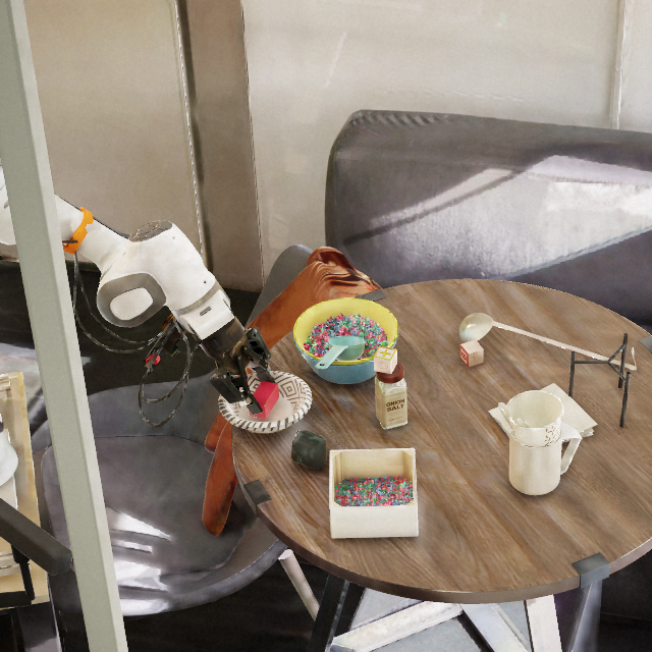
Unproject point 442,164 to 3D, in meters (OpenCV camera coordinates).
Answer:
(0.271, -0.375, 4.082)

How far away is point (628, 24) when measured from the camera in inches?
162.04

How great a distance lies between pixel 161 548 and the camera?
3581 millimetres

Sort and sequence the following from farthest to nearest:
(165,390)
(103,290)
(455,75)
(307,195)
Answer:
(307,195) → (455,75) → (165,390) → (103,290)

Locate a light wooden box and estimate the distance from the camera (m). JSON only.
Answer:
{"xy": [345, 525], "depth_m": 2.634}

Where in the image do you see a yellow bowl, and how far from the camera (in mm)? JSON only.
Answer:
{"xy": [312, 315], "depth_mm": 2988}

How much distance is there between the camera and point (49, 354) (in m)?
0.952

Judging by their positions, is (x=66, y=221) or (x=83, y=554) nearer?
(x=83, y=554)

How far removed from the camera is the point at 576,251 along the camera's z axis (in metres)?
4.038

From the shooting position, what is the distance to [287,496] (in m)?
2.730

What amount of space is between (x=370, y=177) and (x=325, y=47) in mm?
436

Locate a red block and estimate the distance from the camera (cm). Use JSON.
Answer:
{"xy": [264, 390], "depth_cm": 286.4}

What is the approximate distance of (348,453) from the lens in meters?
2.716

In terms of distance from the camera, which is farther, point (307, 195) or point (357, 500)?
point (307, 195)

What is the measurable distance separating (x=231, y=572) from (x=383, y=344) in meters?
0.763

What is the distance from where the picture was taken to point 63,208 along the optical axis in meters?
2.773

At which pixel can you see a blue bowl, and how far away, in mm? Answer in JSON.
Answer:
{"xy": [361, 372], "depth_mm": 2898}

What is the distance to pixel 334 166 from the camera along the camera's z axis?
4.144m

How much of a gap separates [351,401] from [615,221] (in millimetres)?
1305

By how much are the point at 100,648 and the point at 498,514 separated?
1634mm

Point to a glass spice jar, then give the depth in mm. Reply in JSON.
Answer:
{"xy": [395, 417], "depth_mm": 2832}

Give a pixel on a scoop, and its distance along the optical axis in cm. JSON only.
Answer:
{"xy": [341, 349], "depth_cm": 288.8}

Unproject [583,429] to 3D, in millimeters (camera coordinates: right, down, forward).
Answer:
(408, 164, 2789)
